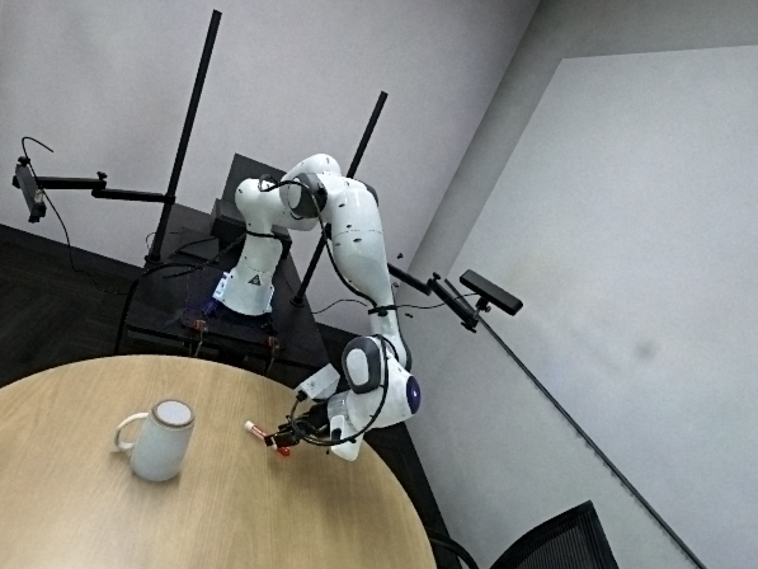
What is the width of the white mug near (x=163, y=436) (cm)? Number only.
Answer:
13.6
